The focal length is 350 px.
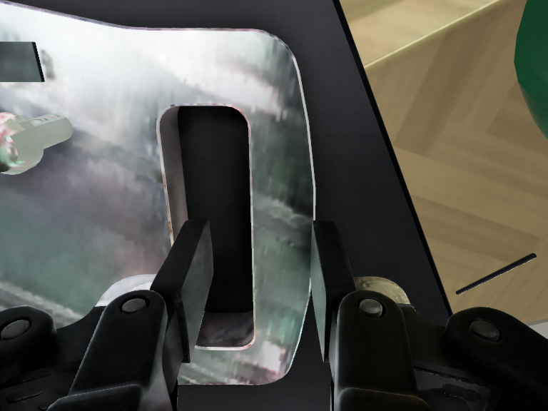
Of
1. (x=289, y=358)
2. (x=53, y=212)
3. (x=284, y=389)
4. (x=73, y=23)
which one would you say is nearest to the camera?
(x=73, y=23)

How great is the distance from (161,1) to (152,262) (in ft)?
0.268

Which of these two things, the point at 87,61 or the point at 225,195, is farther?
the point at 225,195

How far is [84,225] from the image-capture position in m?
0.111

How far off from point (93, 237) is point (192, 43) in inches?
2.69

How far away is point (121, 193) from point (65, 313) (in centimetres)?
5.5

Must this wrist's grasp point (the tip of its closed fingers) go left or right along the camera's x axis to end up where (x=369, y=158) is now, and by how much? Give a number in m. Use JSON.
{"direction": "right", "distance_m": 0.038}

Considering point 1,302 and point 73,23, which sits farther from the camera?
point 1,302

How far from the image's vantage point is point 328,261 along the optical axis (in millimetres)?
85

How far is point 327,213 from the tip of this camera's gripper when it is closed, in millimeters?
32

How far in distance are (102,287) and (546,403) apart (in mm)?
121

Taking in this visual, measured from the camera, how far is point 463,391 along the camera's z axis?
6.0cm

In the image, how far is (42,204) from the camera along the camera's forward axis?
0.109m

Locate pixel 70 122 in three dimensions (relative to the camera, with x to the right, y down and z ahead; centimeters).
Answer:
(-5.8, -2.3, 9.8)

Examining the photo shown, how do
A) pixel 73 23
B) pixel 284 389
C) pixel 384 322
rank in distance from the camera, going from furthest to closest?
pixel 284 389 > pixel 73 23 > pixel 384 322

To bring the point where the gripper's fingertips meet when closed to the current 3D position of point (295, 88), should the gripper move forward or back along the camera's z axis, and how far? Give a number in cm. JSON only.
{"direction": "back", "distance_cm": 1.9}

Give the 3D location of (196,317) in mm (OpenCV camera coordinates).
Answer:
(-20, 29, 88)

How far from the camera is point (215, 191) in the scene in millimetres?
128

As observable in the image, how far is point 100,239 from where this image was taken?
0.113 m

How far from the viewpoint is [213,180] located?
0.127 meters

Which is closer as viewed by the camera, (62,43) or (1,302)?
(62,43)

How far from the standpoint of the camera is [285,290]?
120mm

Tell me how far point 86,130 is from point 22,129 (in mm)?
23

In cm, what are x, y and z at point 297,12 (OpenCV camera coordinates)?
(0.7, -5.8, 10.5)

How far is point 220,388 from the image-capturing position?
16.9cm

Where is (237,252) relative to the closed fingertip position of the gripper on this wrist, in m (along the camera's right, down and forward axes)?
(-0.010, 0.006, 0.026)

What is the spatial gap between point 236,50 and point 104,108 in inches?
1.58
